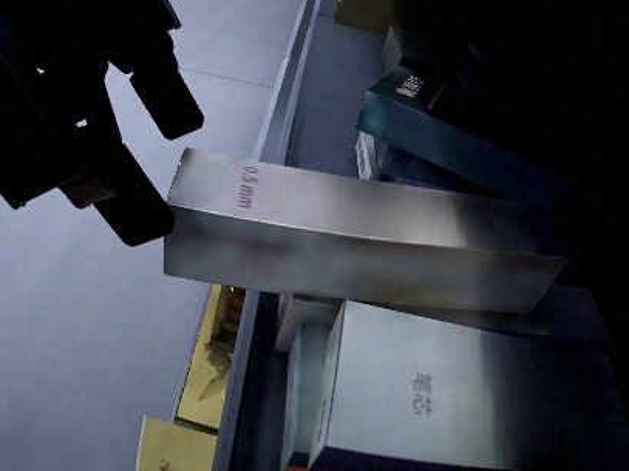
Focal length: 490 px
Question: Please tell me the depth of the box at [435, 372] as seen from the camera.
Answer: About 18.7 cm.

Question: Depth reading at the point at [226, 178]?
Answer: About 20.6 cm.

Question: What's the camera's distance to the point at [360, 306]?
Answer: About 20.5 cm.

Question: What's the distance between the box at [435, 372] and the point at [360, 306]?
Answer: About 4.2 cm.

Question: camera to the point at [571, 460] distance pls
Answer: About 16.5 cm.

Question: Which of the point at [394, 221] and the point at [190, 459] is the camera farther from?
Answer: The point at [190, 459].

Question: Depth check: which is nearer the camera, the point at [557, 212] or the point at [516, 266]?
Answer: The point at [516, 266].

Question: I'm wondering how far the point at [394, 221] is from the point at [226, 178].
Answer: About 7.5 cm.

